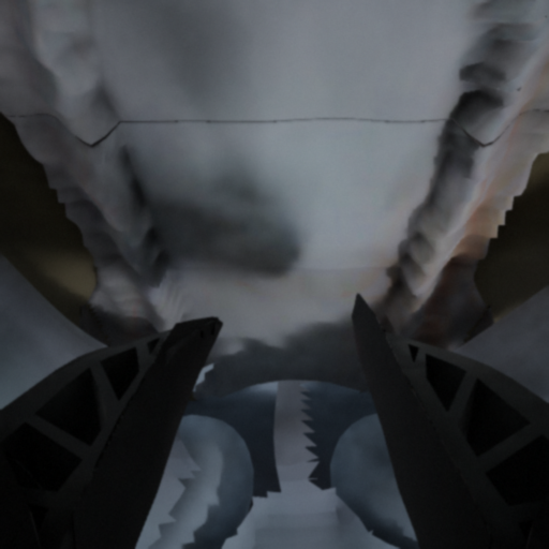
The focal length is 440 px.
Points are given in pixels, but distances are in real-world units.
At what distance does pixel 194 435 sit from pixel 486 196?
0.434 ft

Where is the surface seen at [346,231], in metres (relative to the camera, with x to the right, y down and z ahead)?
(0.022, -0.013, 0.135)

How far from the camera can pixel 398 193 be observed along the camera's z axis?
0.120 m

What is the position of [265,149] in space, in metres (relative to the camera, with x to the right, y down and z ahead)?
(-0.002, -0.031, 0.109)

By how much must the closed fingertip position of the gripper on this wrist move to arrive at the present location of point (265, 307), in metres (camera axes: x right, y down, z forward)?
(-0.006, 0.000, 0.041)

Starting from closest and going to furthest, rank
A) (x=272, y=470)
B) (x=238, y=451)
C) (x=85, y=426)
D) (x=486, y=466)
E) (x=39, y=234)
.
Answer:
(x=486, y=466)
(x=85, y=426)
(x=39, y=234)
(x=238, y=451)
(x=272, y=470)

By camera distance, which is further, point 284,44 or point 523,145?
point 523,145

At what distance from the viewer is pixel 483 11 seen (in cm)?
8.2

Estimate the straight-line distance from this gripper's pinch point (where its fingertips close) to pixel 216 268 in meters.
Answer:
0.035

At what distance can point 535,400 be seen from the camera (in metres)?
0.077

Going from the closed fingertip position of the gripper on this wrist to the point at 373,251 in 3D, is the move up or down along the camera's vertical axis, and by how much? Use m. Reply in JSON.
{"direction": "up", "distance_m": 0.020}

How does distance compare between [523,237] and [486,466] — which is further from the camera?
[523,237]

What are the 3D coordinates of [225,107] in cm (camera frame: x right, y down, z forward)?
(-1.1, -3.7, 9.9)

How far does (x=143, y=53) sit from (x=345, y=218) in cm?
6.9

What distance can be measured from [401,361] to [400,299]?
6.9 cm

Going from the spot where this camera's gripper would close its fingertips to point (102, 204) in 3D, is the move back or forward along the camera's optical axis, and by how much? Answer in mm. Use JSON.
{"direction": "back", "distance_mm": 18}

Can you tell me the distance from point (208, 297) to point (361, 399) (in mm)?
88

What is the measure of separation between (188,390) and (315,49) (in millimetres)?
81

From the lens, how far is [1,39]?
91 mm

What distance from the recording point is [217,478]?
0.534 feet

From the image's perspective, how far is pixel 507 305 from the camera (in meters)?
0.180

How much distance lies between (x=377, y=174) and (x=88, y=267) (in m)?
0.111

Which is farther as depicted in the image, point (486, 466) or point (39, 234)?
point (39, 234)

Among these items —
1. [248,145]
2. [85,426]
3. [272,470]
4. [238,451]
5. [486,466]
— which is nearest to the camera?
[486,466]

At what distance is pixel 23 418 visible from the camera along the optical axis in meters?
0.071

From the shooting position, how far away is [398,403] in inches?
3.47

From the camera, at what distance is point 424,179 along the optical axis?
116 millimetres
